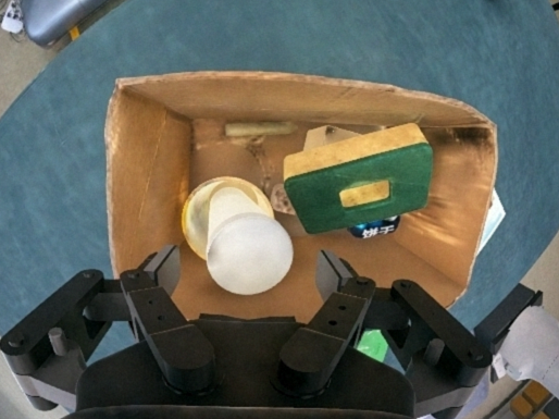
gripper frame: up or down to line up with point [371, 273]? To aim directly at point [371, 273], the end effector must shift, in its own frame, down.
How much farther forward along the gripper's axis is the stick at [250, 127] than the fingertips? The remaining forward travel before the fingers are even with the stick at [250, 127] is 4.9 inches.
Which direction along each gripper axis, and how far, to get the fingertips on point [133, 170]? The hand-frame displacement from the fingertips to point [133, 170] is 2.7 inches to the left, 2.0 inches up and 0.5 inches forward.
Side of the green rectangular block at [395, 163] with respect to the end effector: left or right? Compared with the jaws, the green rectangular block at [395, 163] is off to the right.
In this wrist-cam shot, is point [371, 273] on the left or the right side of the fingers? With respect to the fingers, point [371, 273] is located on the right.
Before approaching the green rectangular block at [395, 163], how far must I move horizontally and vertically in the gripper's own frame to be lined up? Aligning the claw with the green rectangular block at [395, 163] in the gripper's frame takes 3.9 inches to the right and 2.1 inches up.
